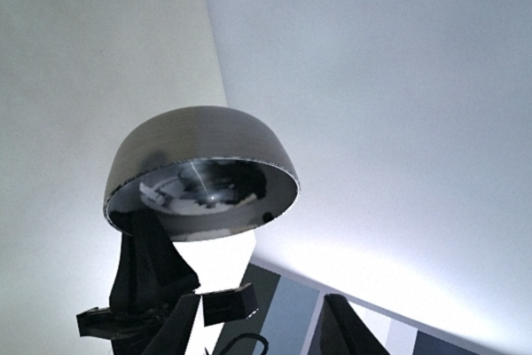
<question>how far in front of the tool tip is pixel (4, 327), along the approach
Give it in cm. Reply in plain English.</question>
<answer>Counting only the direction the gripper points, pixel (4, 327) is ahead of the jaw tips by 20.8cm.</answer>
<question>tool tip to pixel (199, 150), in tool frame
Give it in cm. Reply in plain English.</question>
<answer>Seen from the gripper's frame, the fingertips reach pixel (199, 150) by moving 3.4cm to the left, 2.6cm up and 9.6cm forward.</answer>
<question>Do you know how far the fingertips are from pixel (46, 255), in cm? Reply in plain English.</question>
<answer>The distance separating pixel (46, 255) from the fingertips is 40.3cm.</answer>
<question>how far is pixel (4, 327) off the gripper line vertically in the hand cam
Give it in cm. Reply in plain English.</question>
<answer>In the wrist camera image, the vertical offset of pixel (4, 327) from the gripper's pointing line is 22.4cm down.</answer>
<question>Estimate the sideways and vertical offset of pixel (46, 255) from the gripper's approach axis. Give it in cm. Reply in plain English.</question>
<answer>The alignment correction needed for pixel (46, 255) in the gripper's frame is 25.8cm to the left and 16.3cm down.</answer>
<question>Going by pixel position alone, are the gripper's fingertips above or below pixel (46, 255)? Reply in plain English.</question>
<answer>In the picture, the gripper's fingertips are below pixel (46, 255).</answer>
